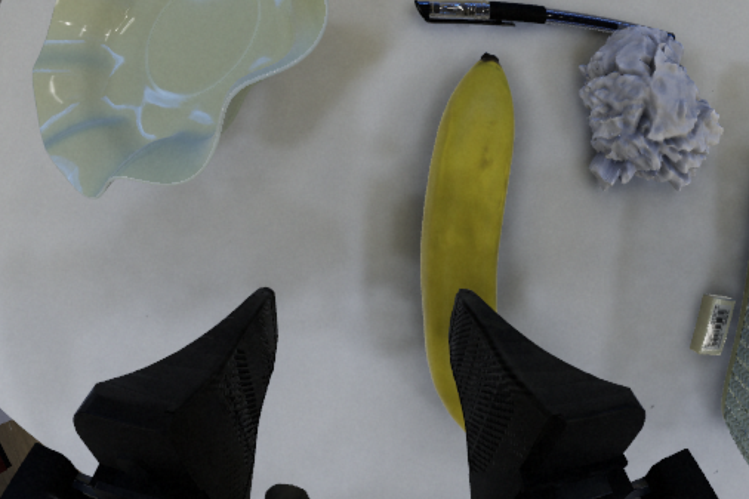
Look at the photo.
required end effector move to reach the light green wavy bowl near 108,83 = left: 17.4 cm, up: 8.5 cm, forward: 11.9 cm
the crumpled paper near 632,122 forward separation from the gripper tips along the gripper's pointing direction = 3.4 cm
the crumpled paper near 632,122 left or right of hand = right
depth of the blue gel pen near 594,22 = 14.6 cm
